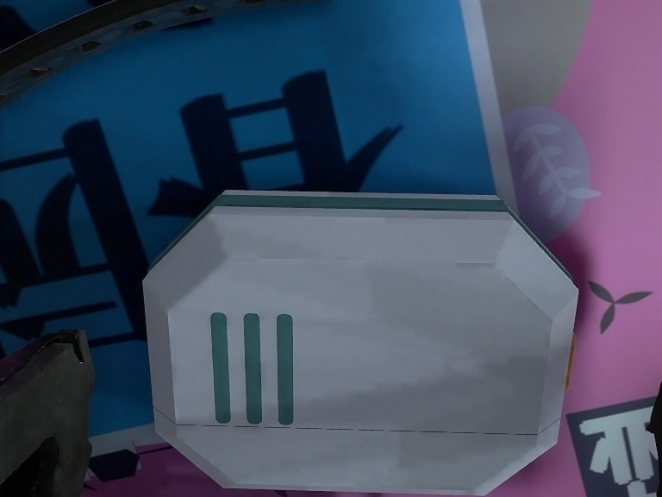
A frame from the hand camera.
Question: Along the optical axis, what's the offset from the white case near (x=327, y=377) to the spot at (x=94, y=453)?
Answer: 3.2 cm

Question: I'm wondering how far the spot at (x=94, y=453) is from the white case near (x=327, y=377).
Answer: 5.8 cm

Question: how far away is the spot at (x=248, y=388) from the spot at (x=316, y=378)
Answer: 1.0 cm

